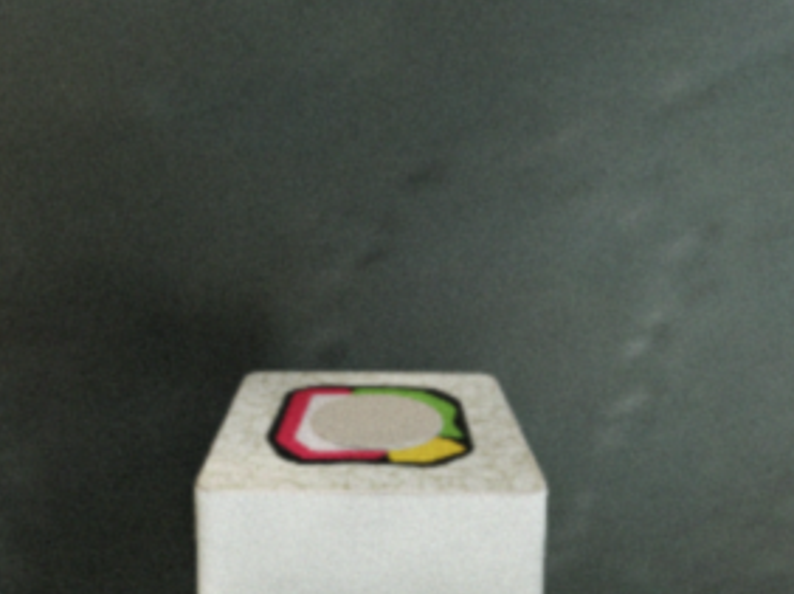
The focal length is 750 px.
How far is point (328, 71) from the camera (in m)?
0.16
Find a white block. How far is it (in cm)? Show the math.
Pixel: (423, 505)
Endpoints: (197, 519), (545, 524)
Apparent size = √((545 − 197)² + (524 − 519)²) = 348 px
Real size ≈ 3.7 cm
Depth = focal length × real size ÷ apparent size = 750 × 3.7 ÷ 348 = 8.0 cm
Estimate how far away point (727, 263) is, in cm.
16.3
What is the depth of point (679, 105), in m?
0.16
